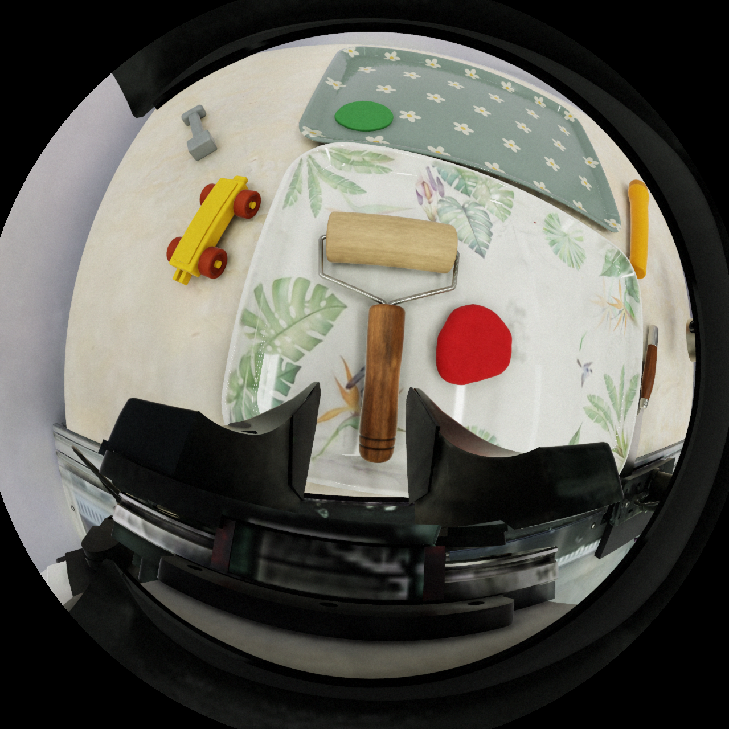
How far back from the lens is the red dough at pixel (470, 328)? Roughly 0.193 metres from the viewpoint.
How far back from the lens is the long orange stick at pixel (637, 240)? Roughly 0.211 metres from the viewpoint.
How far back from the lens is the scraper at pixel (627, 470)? Roughly 0.221 metres from the viewpoint.
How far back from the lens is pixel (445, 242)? Roughly 0.174 metres from the viewpoint.
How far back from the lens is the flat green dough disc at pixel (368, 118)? Roughly 0.213 metres from the viewpoint.
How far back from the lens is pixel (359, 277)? Roughly 0.212 metres from the viewpoint.
